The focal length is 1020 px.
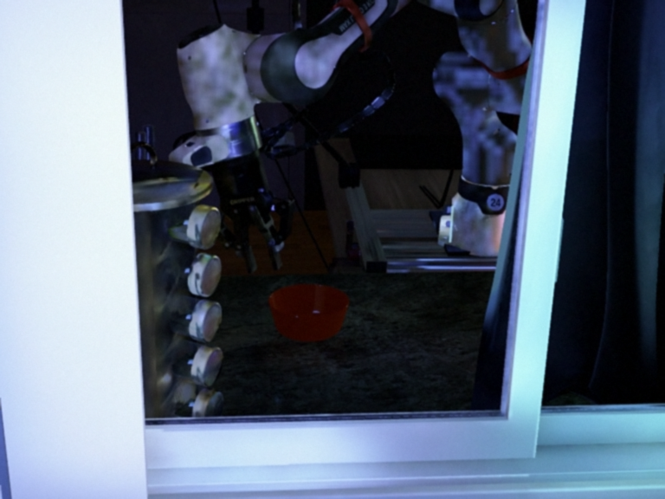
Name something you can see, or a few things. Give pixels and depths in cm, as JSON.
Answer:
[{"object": "spice jar", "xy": [205, 279], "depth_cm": 110.2}, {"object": "red orange bowl", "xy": [322, 306], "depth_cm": 156.2}]

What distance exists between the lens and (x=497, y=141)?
1943 millimetres

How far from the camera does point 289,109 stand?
223.0 cm

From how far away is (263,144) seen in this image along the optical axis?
1.49 meters

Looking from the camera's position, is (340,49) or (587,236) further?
(340,49)

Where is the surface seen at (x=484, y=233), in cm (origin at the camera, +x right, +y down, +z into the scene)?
(29.9, -3.2, 200.0)

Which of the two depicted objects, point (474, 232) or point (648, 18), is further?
point (474, 232)

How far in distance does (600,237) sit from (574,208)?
0.05 meters

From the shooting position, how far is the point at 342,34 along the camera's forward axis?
1.41m

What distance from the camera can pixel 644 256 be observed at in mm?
1133

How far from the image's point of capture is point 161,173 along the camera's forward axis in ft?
3.66

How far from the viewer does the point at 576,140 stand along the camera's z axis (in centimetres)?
112.5

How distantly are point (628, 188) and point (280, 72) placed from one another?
1.628 feet

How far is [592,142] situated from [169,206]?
47.0cm

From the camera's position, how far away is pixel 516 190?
113.8cm

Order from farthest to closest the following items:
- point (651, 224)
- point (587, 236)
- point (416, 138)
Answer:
point (416, 138) > point (587, 236) > point (651, 224)

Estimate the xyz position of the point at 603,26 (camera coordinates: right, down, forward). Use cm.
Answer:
(28.7, -23.5, 107.4)

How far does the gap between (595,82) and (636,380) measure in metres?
0.38
